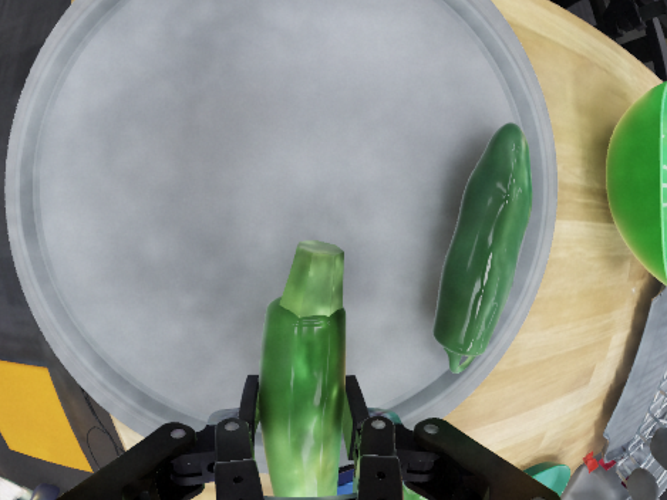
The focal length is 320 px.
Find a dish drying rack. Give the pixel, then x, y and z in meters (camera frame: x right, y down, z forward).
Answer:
(619, 415), at (0.355, 0.185, 0.242)

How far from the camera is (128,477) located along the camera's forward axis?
0.058 m

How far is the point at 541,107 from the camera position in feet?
0.519

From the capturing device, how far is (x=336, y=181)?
15.3 cm

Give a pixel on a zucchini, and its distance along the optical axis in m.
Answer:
[296,385], 0.111 m

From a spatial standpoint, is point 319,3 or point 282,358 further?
point 319,3

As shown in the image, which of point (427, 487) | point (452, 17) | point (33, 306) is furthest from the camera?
point (452, 17)

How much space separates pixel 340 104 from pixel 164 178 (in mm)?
93

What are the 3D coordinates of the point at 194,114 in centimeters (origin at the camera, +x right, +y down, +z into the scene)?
(-6.5, -6.6, 13.4)

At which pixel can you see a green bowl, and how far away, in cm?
[647, 226], 13.9 cm

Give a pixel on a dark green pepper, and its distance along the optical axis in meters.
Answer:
(494, 267), 0.141 meters

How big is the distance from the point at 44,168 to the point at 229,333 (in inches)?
5.57

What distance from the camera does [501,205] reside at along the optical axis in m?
0.137

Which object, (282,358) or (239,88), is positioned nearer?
(282,358)

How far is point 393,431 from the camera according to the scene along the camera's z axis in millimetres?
95

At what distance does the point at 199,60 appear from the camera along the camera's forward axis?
129mm

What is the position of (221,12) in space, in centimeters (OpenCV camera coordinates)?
(-5.2, -12.4, 12.6)

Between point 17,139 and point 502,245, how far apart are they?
0.261 metres

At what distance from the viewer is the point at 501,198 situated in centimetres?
13.7

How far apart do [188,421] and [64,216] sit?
0.460 feet

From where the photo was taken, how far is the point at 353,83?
146mm
